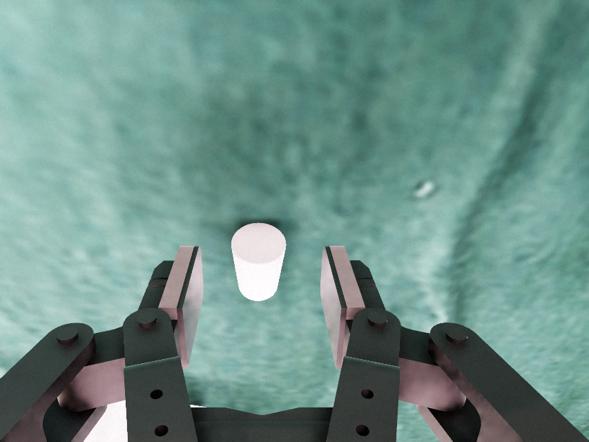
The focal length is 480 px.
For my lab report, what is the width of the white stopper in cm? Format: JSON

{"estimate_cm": 1.8}

